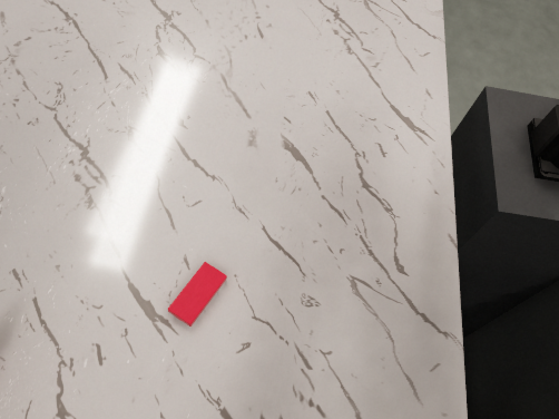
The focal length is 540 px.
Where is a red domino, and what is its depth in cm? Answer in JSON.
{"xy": [204, 293], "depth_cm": 38.2}
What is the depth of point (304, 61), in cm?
50.2
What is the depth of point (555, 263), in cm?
54.8
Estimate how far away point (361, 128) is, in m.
0.478
